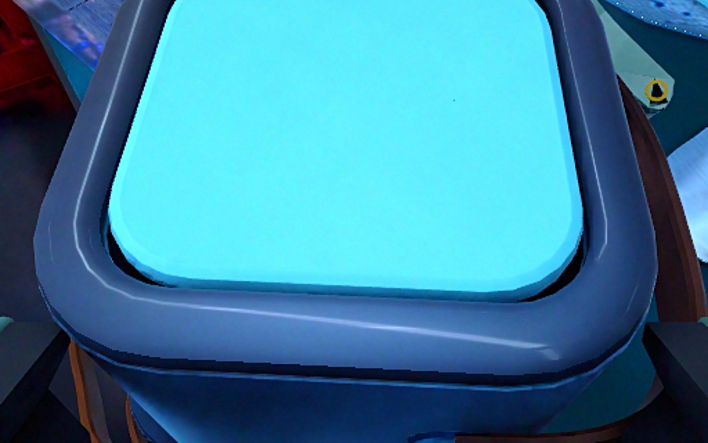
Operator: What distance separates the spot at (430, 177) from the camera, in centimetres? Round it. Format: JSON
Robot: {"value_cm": 9}
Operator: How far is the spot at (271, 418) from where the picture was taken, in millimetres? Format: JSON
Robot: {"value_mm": 92}
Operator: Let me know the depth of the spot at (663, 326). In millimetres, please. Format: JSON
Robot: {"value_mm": 81}
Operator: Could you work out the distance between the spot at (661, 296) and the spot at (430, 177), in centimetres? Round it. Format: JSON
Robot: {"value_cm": 6}
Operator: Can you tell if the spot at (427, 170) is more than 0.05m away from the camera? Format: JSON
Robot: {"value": true}
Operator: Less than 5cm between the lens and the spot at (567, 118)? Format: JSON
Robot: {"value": false}
